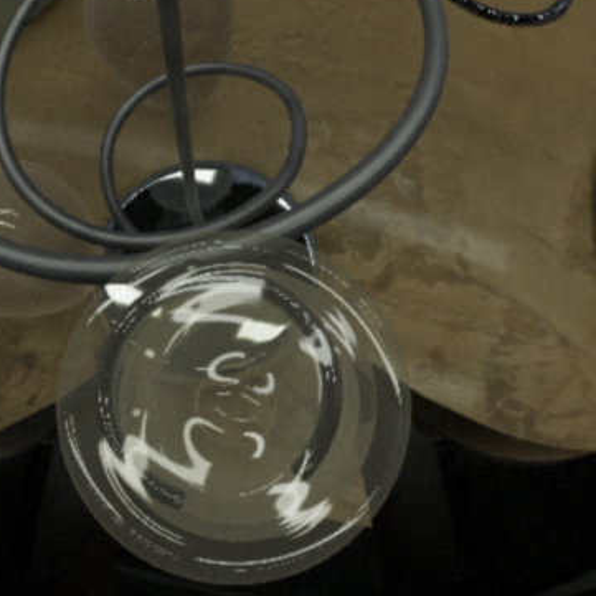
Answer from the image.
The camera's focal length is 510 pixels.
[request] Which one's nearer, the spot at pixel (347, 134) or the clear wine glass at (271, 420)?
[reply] The clear wine glass at (271, 420)
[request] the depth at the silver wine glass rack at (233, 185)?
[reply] 324 millimeters
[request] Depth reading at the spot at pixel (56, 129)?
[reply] 342 millimeters
